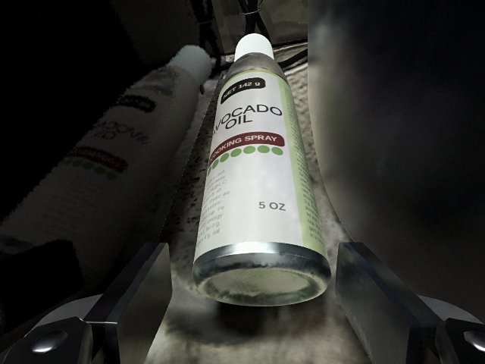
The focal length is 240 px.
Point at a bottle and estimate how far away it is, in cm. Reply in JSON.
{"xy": [260, 235], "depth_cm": 7.6}
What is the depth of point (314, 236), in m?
0.08
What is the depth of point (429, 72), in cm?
4.8
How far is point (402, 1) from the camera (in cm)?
4.8
